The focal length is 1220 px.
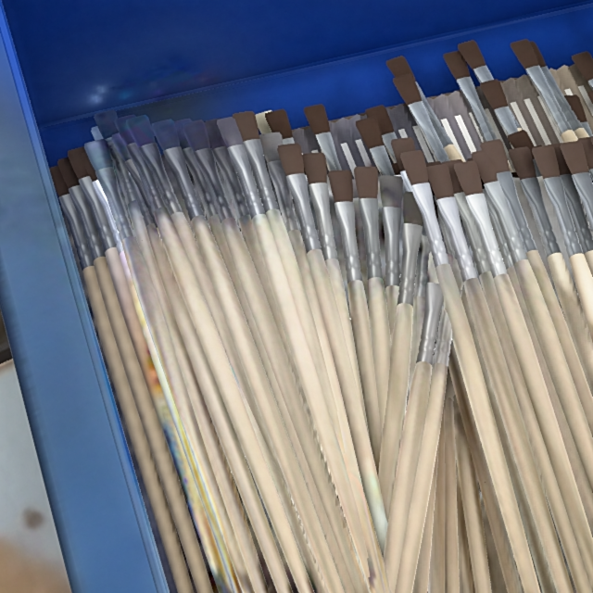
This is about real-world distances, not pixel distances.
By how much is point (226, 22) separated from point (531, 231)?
12.4cm

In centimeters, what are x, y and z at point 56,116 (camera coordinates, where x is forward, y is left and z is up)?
(42.5, 8.4, 6.3)

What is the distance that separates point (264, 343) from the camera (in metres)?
0.340

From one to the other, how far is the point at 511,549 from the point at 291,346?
81 mm

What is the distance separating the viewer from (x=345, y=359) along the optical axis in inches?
13.27

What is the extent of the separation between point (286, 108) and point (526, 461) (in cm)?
16.7

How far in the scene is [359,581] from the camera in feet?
1.006

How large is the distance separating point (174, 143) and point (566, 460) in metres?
0.151

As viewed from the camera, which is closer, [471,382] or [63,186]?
[471,382]

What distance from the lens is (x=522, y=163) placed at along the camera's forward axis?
1.262ft

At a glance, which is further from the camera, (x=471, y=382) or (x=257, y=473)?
(x=471, y=382)

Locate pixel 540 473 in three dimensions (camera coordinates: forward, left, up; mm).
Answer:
(337, -67, -49)

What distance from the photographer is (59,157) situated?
16.66 inches

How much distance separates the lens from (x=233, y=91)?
44.1 cm

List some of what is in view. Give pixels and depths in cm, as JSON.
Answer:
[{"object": "brush", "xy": [371, 402], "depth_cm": 33.5}]

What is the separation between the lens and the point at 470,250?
369 mm

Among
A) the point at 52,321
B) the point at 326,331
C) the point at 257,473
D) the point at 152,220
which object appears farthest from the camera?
the point at 152,220

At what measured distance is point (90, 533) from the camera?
25.6 cm
